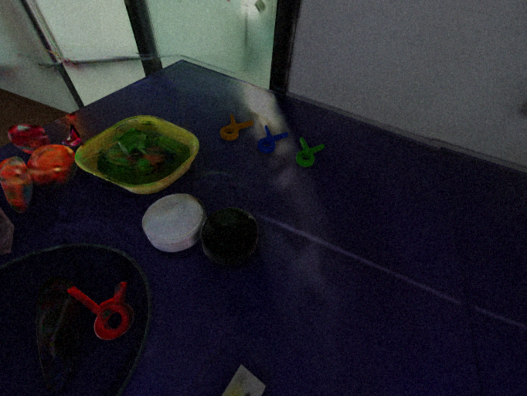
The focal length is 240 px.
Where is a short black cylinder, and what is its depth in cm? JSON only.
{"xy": [226, 246], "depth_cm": 55.0}
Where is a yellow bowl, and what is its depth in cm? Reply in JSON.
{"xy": [144, 123], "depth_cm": 76.2}
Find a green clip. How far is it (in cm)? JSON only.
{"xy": [301, 162], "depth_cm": 83.2}
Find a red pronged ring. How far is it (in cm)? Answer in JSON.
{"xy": [127, 311], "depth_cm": 44.6}
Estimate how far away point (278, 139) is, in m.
0.920
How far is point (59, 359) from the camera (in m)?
0.404
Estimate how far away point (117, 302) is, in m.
0.450
